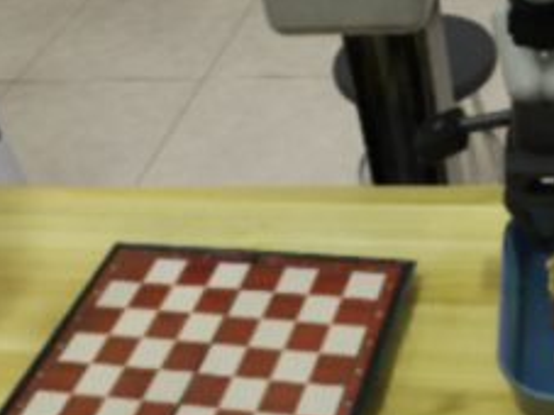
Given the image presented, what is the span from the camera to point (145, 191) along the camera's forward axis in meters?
1.21

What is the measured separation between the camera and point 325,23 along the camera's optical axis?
3.282 feet

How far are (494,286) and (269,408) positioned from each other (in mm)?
247

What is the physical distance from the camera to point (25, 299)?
3.622 ft

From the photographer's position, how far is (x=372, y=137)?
1224mm

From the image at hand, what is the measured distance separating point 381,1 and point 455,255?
26.4 cm

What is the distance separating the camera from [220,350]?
0.94 m

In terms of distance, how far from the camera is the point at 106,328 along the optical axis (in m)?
1.00

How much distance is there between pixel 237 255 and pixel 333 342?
0.559 ft

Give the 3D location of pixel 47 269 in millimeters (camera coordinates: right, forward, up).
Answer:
(-240, 1134, -65)

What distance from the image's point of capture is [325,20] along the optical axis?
998mm

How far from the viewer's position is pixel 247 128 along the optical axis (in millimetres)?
2656

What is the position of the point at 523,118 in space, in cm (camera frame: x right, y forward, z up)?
(19.6, 78.0, 7.1)

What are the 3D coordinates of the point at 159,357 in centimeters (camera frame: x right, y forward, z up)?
(-10.3, 95.0, -13.5)

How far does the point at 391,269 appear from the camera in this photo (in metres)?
0.97
